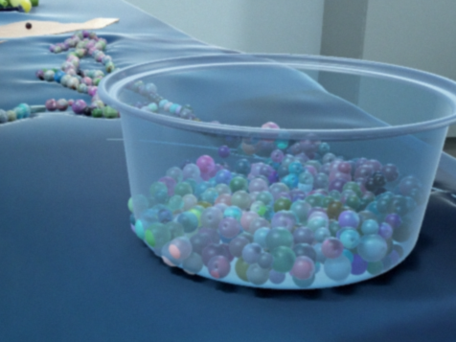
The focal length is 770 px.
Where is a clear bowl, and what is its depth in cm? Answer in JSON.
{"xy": [171, 125], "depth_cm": 24.3}
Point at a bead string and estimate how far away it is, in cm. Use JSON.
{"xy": [96, 46], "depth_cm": 76.0}
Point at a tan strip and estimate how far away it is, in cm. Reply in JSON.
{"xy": [9, 32], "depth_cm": 86.6}
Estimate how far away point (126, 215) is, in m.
0.345
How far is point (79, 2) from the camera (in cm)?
118.1
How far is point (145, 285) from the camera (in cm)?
28.2
